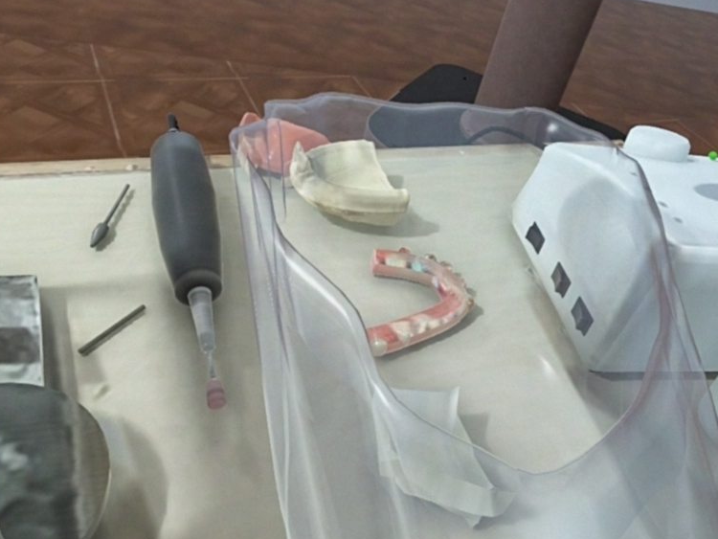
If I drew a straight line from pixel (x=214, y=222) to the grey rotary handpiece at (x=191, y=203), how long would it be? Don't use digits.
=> Thirteen millimetres.
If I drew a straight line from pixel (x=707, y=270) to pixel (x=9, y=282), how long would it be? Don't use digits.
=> Two hundred seventy-six millimetres.
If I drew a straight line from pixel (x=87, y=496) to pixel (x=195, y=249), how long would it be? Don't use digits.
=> One hundred eight millimetres.
